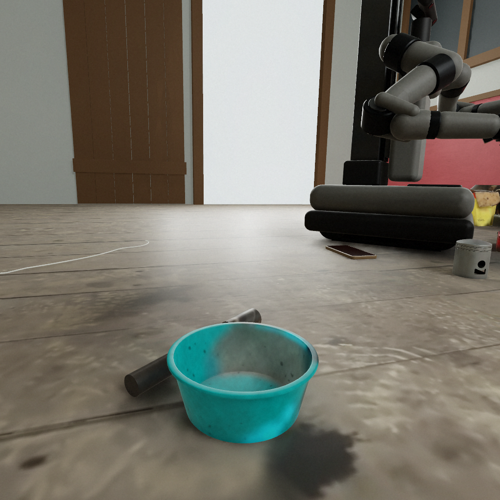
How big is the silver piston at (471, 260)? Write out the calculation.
Physical size ≈ 8.5 cm
Opposite edges: (469, 278), (474, 239)
Size in the image = √((474 - 469)² + (278 - 239)²) = 39 px
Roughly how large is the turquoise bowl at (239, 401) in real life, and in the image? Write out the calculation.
Physical size ≈ 9.6 cm
Opposite edges: (177, 382), (308, 382)
Size in the image = 308 - 177 = 131 px
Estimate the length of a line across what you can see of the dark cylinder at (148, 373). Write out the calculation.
Physical size ≈ 2.1 cm
Opposite edges: (144, 365), (154, 385)
Size in the image = √((154 - 144)² + (385 - 365)²) = 22 px
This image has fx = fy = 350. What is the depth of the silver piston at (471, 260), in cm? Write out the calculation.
Depth = focal length × physical size / size in the image = 350 × 8.5 / 39 = 76.3 cm
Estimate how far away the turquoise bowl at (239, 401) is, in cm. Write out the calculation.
Depth = focal length × physical size / size in the image = 350 × 9.6 / 131 = 25.6 cm
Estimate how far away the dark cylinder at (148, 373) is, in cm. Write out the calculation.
Depth = focal length × physical size / size in the image = 350 × 2.1 / 22 = 33.4 cm
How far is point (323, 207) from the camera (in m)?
1.145
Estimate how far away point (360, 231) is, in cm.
108.1
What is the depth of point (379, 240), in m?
1.159
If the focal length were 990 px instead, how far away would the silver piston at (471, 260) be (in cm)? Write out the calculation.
Depth = focal length × physical size / size in the image = 990 × 8.5 / 39 = 215.8 cm
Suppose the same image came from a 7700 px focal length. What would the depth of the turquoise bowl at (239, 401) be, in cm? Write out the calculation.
Depth = focal length × physical size / size in the image = 7700 × 9.6 / 131 = 564.3 cm
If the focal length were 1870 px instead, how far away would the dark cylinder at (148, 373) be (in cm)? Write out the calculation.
Depth = focal length × physical size / size in the image = 1870 × 2.1 / 22 = 178.5 cm
